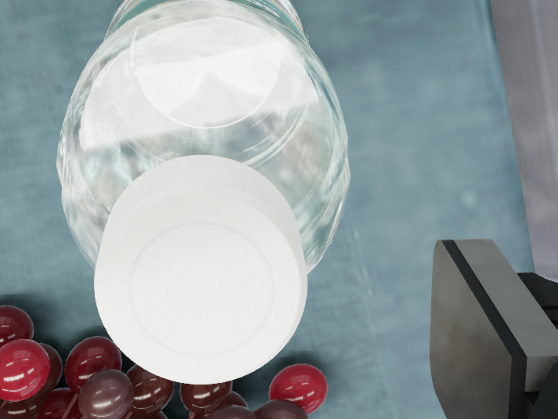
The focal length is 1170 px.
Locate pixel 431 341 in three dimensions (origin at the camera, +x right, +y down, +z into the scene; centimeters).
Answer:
(2.1, 1.8, 16.1)

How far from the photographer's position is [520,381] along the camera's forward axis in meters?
0.123

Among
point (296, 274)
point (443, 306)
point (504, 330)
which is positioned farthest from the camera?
point (296, 274)

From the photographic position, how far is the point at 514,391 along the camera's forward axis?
123mm

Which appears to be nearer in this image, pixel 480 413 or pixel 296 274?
pixel 480 413

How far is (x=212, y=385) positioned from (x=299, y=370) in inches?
1.25

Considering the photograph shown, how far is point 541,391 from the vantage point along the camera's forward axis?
0.113 meters

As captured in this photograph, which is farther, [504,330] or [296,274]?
[296,274]

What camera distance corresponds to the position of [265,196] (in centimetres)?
17.9

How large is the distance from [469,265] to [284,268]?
0.125ft

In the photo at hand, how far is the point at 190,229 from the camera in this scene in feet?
0.568

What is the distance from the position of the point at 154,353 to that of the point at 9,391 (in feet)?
0.706

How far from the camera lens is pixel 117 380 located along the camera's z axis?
394mm

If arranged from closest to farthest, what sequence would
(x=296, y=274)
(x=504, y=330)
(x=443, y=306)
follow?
(x=504, y=330), (x=443, y=306), (x=296, y=274)

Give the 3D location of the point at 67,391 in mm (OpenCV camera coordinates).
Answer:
(-76, 65, 417)

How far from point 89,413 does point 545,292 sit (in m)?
0.271

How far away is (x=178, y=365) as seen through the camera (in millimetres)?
179

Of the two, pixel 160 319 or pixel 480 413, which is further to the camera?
pixel 160 319

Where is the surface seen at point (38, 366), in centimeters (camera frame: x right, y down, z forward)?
(-7.9, 5.1, 37.9)

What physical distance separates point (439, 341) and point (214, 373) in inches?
1.57

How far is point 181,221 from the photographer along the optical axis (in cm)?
17.3

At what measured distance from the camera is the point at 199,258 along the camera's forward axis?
0.572 ft

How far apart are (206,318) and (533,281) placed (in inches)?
2.03
